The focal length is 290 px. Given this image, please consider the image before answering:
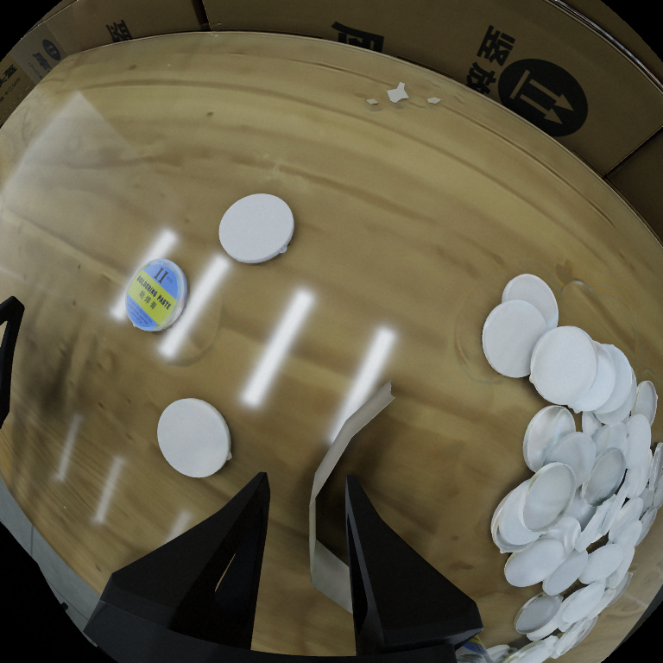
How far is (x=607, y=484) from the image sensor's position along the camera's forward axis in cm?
15.1

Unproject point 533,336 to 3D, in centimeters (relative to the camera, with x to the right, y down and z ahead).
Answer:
(14.4, 0.3, 17.5)

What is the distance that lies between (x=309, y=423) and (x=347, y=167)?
19.2cm

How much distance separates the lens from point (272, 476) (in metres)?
0.174

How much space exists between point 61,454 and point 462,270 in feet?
1.231

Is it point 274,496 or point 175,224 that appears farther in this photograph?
point 175,224

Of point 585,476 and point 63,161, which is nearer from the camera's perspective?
point 585,476

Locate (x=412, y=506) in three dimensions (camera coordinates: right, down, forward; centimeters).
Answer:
(5.5, 11.8, 17.0)

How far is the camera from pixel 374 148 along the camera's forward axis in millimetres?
211

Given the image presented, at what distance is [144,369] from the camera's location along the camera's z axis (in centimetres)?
18.4

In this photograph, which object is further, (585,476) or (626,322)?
(626,322)

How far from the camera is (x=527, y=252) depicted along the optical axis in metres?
0.198

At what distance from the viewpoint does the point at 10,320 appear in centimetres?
10.6

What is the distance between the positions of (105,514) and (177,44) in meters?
0.618

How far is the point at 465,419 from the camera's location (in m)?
0.179

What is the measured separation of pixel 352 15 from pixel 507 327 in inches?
15.30

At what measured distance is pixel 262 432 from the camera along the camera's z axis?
0.585ft
